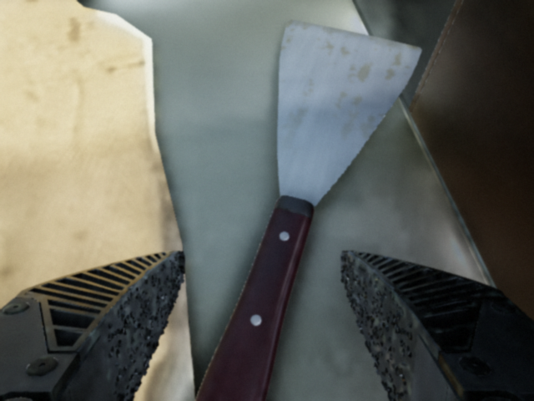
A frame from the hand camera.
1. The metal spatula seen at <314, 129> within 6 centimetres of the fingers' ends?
no
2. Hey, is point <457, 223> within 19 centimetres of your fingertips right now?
yes
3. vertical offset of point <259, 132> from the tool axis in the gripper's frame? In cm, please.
up by 3.8 centimetres
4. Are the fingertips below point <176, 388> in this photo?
no
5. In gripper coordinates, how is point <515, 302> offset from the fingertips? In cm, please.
right by 10.3 centimetres, then down by 2.4 centimetres, then forward by 1.3 centimetres
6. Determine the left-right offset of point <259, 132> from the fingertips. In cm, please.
left by 0.2 centimetres
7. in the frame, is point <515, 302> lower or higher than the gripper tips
lower
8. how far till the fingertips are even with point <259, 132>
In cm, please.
about 8.4 centimetres
